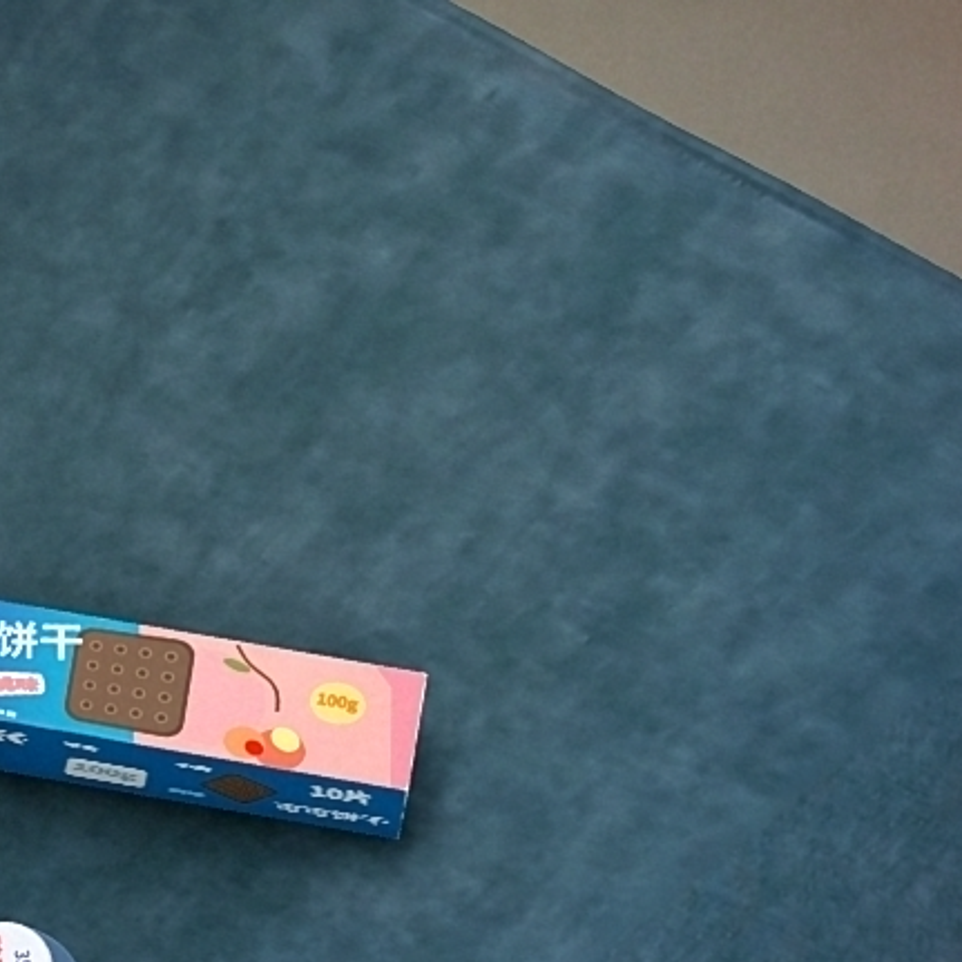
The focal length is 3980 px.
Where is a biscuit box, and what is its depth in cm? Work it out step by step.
Location: (177, 710)
Edge pixels: (132, 791), (160, 627)
Apparent size = √((160 − 132)² + (791 − 627)²) = 166 px
Real size ≈ 6.7 cm
Distance from the camera = focal length × real size ÷ apparent size = 3980 × 6.7 ÷ 166 = 160.6 cm
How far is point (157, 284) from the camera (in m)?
1.65
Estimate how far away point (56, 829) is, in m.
1.54
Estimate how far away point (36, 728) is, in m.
1.51
